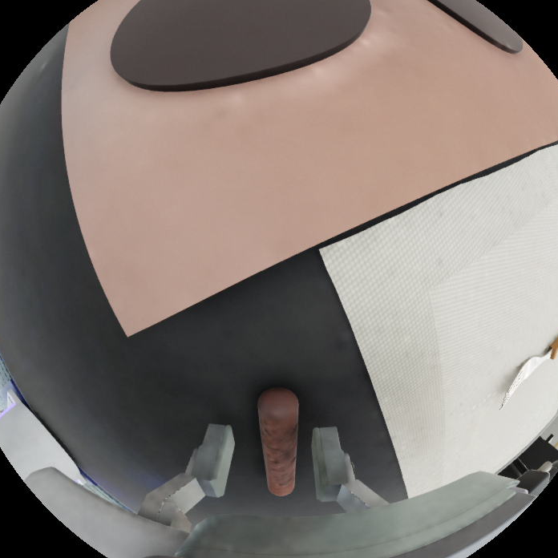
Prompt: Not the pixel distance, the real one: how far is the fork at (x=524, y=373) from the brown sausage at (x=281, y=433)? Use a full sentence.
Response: The distance from the fork at (x=524, y=373) to the brown sausage at (x=281, y=433) is 21.0 cm.

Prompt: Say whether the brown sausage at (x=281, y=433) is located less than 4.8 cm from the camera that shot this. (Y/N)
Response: N.

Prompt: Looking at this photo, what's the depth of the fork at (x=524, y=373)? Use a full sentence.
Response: In camera coordinates, the fork at (x=524, y=373) has a depth of 10.3 cm.

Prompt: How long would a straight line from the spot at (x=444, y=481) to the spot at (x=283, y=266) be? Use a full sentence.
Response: The Euclidean distance from the spot at (x=444, y=481) to the spot at (x=283, y=266) measures 30.0 cm.

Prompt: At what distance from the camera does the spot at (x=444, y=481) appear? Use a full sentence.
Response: The spot at (x=444, y=481) lies at roughly 13.7 cm from the camera.

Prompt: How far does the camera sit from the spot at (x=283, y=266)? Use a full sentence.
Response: From where the picture was taken, the spot at (x=283, y=266) is about 9.8 cm away.

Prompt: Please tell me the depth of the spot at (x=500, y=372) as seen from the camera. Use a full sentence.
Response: From the look of it, the spot at (x=500, y=372) is 10.6 cm from the camera.

